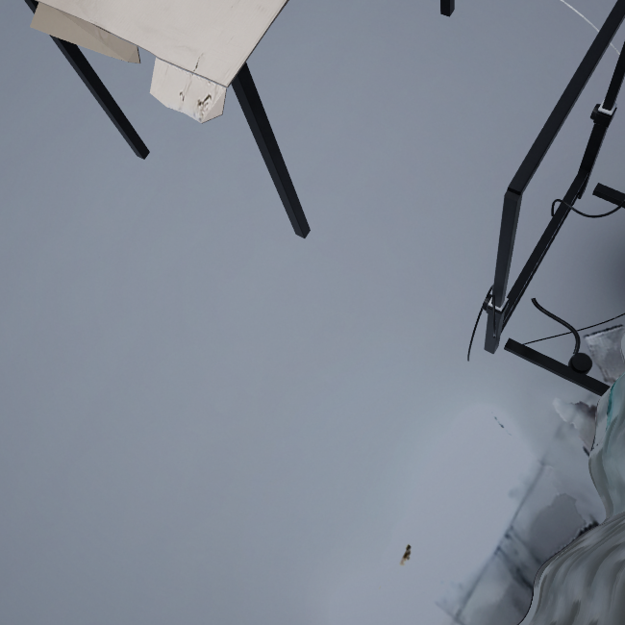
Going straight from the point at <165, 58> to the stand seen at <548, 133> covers 65 cm.
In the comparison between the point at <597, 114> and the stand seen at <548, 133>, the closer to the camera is the stand seen at <548, 133>.
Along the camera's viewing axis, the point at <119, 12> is 127 cm out.
